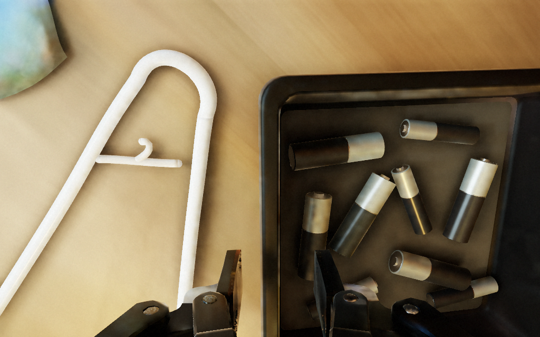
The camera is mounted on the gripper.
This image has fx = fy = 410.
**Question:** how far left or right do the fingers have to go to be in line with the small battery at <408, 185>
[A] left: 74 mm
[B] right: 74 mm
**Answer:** [B] right: 74 mm

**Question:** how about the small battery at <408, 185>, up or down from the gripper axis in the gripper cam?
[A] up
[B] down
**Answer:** [A] up

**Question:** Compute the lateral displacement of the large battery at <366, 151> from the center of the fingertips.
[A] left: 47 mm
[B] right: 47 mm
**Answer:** [B] right: 47 mm

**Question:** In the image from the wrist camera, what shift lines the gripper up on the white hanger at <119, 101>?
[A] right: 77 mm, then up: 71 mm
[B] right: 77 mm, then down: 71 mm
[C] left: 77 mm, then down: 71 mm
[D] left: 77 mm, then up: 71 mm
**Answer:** [D] left: 77 mm, then up: 71 mm

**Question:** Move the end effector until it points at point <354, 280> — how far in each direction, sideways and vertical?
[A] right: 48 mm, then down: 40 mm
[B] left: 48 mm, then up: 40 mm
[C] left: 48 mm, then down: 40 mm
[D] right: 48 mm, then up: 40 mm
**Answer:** [A] right: 48 mm, then down: 40 mm

